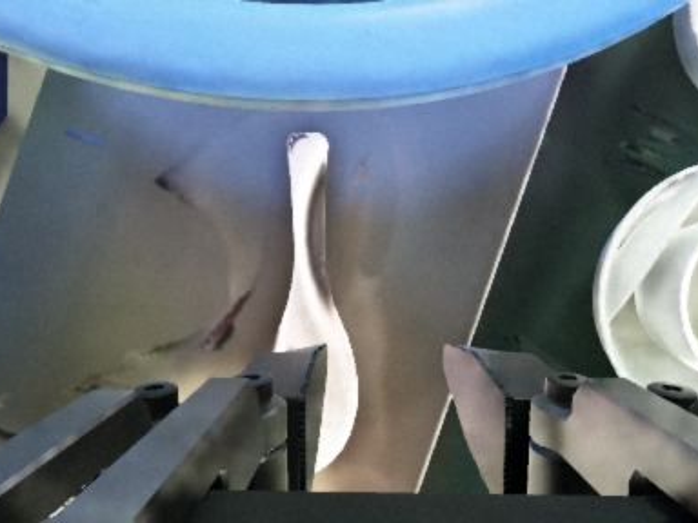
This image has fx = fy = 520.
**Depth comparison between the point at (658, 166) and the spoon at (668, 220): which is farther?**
point at (658, 166)

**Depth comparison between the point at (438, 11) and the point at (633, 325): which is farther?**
point at (633, 325)

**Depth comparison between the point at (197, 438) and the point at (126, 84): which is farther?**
point at (126, 84)

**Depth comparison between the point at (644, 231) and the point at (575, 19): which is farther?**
point at (644, 231)

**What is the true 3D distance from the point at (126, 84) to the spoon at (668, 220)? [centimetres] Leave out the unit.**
19.7

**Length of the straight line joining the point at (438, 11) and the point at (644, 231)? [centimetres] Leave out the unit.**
14.7

